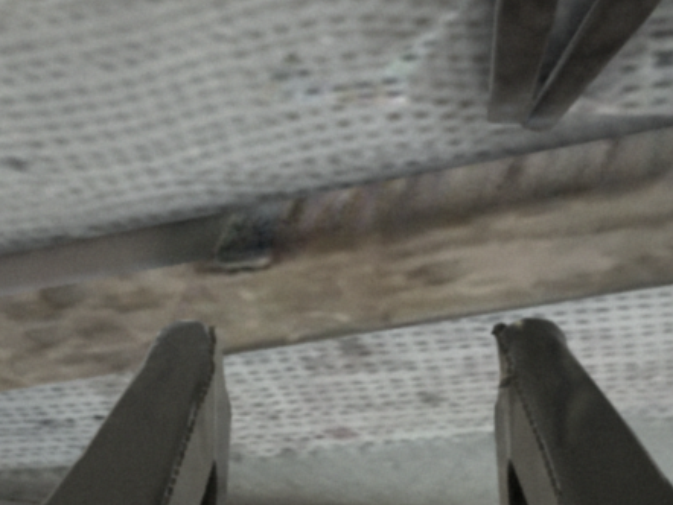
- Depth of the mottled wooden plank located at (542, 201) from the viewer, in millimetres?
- It's roughly 217 mm from the lens.
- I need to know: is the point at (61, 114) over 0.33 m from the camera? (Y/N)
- N
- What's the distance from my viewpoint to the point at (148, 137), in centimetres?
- The camera is 22.5 cm from the point at (148, 137).
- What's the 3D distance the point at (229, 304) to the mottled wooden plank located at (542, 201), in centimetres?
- roughly 6.8 cm
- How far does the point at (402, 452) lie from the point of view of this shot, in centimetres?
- Its depth is about 33.1 cm.
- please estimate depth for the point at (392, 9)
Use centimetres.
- Looks like 19.7 cm.
